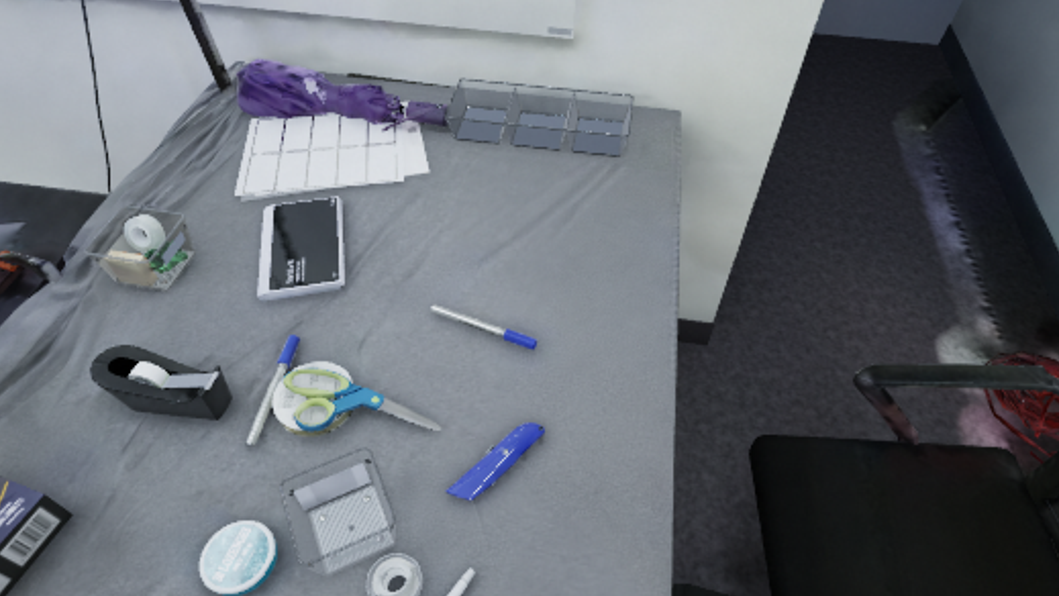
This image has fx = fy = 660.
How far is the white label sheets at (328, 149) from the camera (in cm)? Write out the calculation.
Real span ≈ 28.0 cm
Opposite edges: (243, 157), (403, 143)
Span in the image = √((403 − 243)² + (157 − 143)²) = 161 px
Depth = focal length × real span ÷ span in the image = 660 × 28.0 ÷ 161 = 114.8 cm
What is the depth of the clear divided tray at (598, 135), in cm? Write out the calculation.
Real span ≈ 33.5 cm
Opposite edges: (446, 107), (630, 126)
Span in the image = √((630 − 446)² + (126 − 107)²) = 185 px
Depth = focal length × real span ÷ span in the image = 660 × 33.5 ÷ 185 = 119.5 cm
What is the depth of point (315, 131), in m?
1.209
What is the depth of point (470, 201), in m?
1.103
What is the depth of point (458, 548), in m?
0.737
